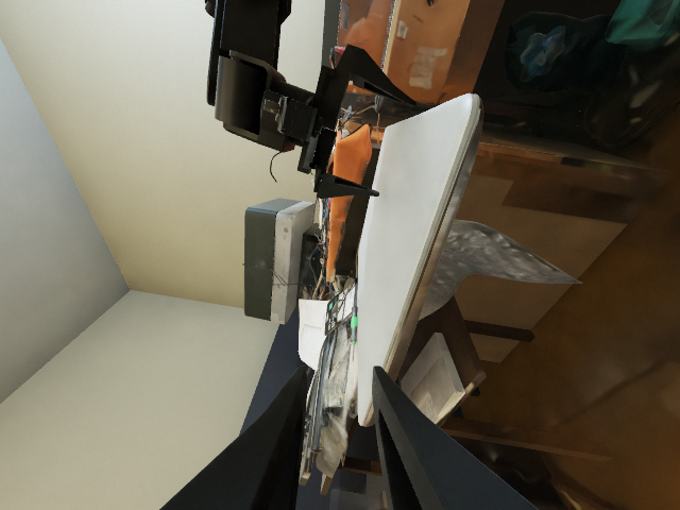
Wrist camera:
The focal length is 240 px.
Prompt: Tell me the distance between the camera and the dark grey bar near column 318, row 428.
A: 1.420 meters
B: 0.325 meters
C: 0.868 meters
D: 0.531 meters
Response: D

Prompt: Could you check which is nearer to the camera, the white paper near column 310, row 313 or the silver laptop near column 412, row 244?
A: the white paper
B: the silver laptop
Response: B

Prompt: What is the direct line distance between the silver laptop near column 412, row 244 and the printer near column 287, row 219?
A: 0.752 meters
B: 0.418 meters
C: 1.352 meters
D: 0.232 meters
Response: A

Prompt: Find the distance between the orange cloth near column 357, row 153 and the camera.
A: 0.244 meters
B: 0.522 meters
C: 2.374 meters
D: 1.113 meters
Response: B

